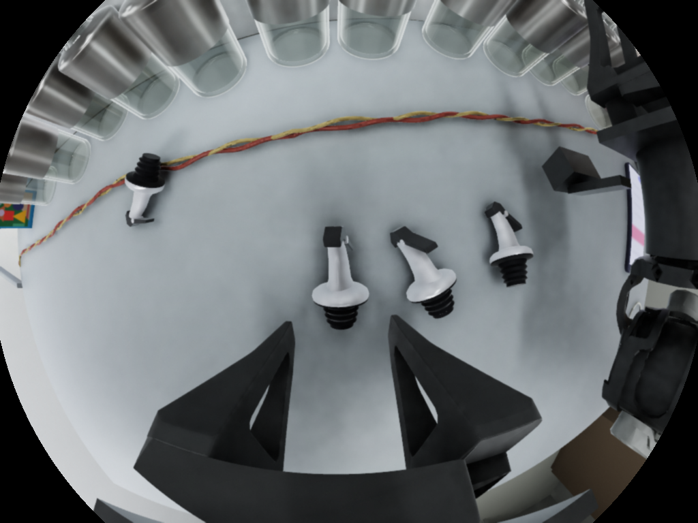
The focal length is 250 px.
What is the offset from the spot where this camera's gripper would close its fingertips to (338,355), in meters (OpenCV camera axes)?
(-0.004, 0.035, 0.053)

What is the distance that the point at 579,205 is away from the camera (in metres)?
0.168

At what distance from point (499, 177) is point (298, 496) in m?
0.214

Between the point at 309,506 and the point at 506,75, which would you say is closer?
the point at 309,506

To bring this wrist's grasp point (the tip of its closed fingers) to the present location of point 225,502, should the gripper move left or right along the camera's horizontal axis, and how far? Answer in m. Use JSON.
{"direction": "left", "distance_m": 0.019}

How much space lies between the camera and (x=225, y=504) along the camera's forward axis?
0.025m

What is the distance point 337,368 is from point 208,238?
0.433ft

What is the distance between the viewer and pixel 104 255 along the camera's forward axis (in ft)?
0.492

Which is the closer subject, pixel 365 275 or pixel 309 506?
pixel 309 506

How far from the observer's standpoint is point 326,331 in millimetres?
165

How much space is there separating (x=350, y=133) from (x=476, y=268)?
0.437 ft

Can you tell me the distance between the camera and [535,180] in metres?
0.164

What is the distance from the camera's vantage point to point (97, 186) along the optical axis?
0.144 m

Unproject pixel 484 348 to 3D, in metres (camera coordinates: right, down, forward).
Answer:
(0.111, 0.071, 0.172)

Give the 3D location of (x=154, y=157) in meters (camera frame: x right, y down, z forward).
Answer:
(-0.138, -0.074, 0.126)

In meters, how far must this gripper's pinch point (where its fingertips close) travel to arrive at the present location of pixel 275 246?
0.076

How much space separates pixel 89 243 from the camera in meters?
0.148

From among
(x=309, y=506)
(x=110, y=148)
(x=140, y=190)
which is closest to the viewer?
(x=309, y=506)

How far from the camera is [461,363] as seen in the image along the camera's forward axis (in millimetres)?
62

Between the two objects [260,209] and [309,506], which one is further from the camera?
[260,209]

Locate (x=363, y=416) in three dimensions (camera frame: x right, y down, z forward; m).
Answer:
(0.012, 0.125, 0.172)

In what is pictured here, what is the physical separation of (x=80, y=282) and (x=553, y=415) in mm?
572

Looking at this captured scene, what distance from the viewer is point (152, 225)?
5.97 inches

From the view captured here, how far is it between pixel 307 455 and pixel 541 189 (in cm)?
31.7

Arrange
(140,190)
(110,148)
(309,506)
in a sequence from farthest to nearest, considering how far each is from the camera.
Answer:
(110,148)
(140,190)
(309,506)

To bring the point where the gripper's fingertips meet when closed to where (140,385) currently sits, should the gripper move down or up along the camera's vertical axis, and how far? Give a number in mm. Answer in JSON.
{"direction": "down", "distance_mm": 92}

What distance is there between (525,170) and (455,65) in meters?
0.111
